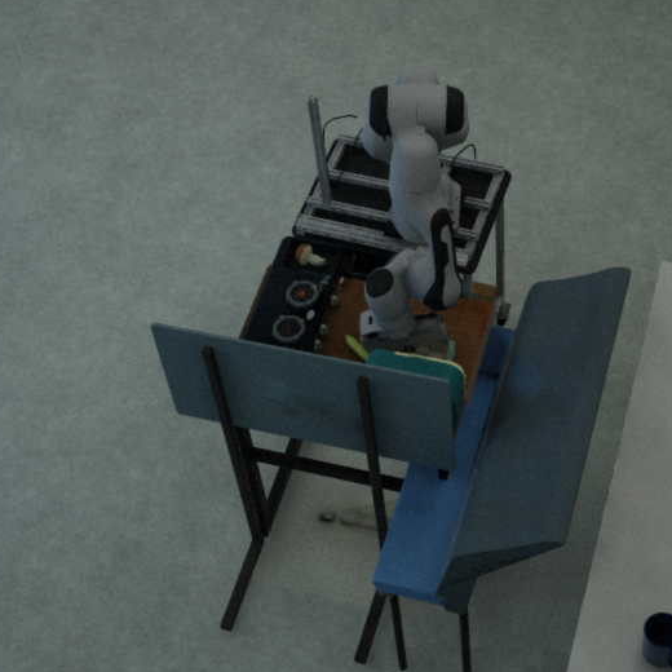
Prompt: Determine whether the mug at x=667, y=635 is located at a distance greater than 2 metres from the camera. Return JSON.
Response: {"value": true}

Prompt: Distance from camera: which is greater, pixel x=614, y=666 or pixel x=328, y=341? Return JSON.
Response: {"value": "pixel x=328, y=341"}

Prompt: How far is pixel x=608, y=564 from me, looking through this camera? Report lengths in meters. Roughly is fine. Return JSON.
Response: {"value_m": 3.4}

Prompt: Tell me how far into the scene pixel x=542, y=473 sits, measured from the camera. Report lengths in meters. Roughly is fine. Return JSON.
Response: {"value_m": 3.4}

Prompt: is the camera less than 1.9 metres away from pixel x=624, y=507
Return JSON.
Response: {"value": false}

Prompt: So how far away from us is pixel x=463, y=547 in this picture? Report lengths in meters. Roughly is fine. Return JSON.
Response: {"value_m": 3.4}

